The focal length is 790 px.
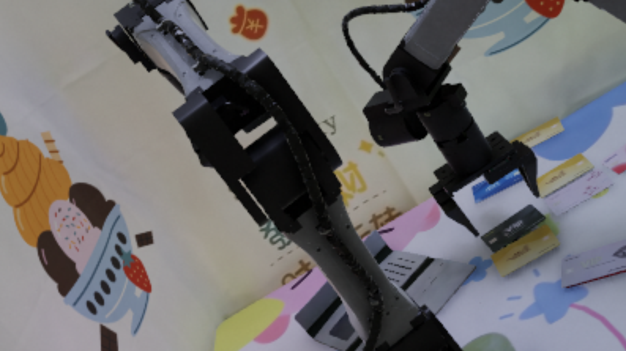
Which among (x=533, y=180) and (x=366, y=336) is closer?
(x=366, y=336)

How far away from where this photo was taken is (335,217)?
2.292ft

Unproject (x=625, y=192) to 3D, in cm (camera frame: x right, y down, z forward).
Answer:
(40.3, 2.2, 102.7)

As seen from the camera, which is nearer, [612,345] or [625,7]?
[625,7]

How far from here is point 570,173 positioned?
1.13 m

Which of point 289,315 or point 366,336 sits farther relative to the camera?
point 289,315

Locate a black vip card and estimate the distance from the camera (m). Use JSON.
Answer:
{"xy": [499, 236], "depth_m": 1.108}

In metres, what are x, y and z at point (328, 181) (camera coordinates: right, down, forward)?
(0.013, 0.005, 0.676)

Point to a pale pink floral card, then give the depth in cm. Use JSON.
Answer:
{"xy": [587, 191], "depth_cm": 107.4}

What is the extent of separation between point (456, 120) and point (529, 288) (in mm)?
228

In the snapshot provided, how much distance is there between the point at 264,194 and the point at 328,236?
0.251ft

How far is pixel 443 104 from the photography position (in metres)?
0.96

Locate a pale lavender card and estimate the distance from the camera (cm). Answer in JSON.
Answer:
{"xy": [607, 254], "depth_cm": 94.4}

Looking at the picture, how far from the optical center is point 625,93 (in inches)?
48.21

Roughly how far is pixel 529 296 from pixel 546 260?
0.06 metres

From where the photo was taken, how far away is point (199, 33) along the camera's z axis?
717mm

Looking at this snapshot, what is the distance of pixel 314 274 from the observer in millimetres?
1337

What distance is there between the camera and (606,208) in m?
1.02

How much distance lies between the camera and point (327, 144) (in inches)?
26.00

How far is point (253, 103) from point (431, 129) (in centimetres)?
36.5
